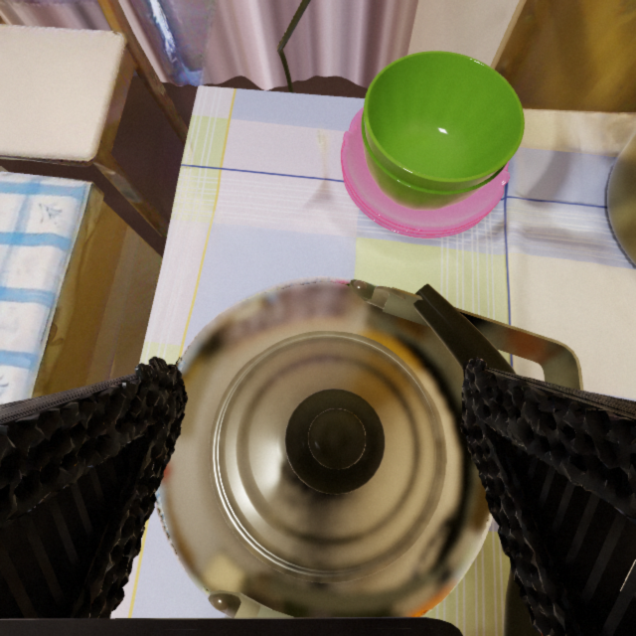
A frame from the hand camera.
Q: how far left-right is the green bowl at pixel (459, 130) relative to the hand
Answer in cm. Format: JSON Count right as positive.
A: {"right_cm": 15.6}
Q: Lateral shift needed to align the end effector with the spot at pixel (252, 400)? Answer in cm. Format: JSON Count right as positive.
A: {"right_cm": -3.3}
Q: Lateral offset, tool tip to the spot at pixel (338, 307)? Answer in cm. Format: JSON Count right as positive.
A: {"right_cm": 1.1}
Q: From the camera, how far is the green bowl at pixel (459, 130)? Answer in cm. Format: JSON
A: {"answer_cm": 40.6}
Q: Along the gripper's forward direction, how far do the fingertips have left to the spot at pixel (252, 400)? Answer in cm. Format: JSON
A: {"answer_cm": 6.6}
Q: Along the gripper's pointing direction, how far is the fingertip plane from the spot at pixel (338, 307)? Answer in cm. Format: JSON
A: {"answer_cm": 10.8}
